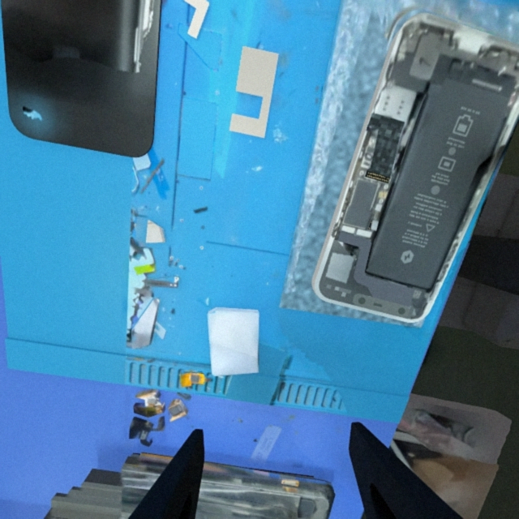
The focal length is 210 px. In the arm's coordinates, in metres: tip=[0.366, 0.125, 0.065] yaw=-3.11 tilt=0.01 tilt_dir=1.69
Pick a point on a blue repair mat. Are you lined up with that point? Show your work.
Blue repair mat: at (73, 310)
Spot straight below the gripper: (268, 336)
Error right in the picture ≈ -0.128 m
Error up in the picture ≈ 0.019 m
Picture right, in the arm's axes = (cos(yaw), sin(yaw)) = (cos(-3.11), sin(-3.11)) = (-1.000, -0.032)
Picture up, in the arm's axes = (-sin(yaw), cos(yaw)) = (0.032, -1.000)
Move = error right × picture right + error up × picture up = -0.128 × (-1.000, -0.032) + 0.019 × (0.032, -1.000) = (0.129, -0.015) m
New position = tip + move = (0.366, 0.125) + (0.129, -0.015) = (0.495, 0.110) m
Length of the move = √(0.129² + (-0.015)²) = 0.130 m
Lined up (within 0.02 m)? 0.130 ≥ 0.02, so no
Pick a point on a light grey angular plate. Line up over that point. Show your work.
Light grey angular plate: at (255, 62)
Spot straight below the gripper: (268, 336)
Error right in the picture ≈ -0.009 m
Error up in the picture ≈ 0.155 m
Picture right, in the arm's axes = (cos(yaw), sin(yaw)) = (cos(-3.11), sin(-3.11)) = (-1.000, -0.032)
Picture up, in the arm's axes = (-sin(yaw), cos(yaw)) = (0.032, -1.000)
Move = error right × picture right + error up × picture up = -0.009 × (-1.000, -0.032) + 0.155 × (0.032, -1.000) = (0.014, -0.155) m
New position = tip + move = (0.366, 0.125) + (0.014, -0.155) = (0.380, -0.030) m
Length of the move = √(0.014² + (-0.155)²) = 0.156 m
Already lined up (within 0.02 m)? 0.156 ≥ 0.02, so no
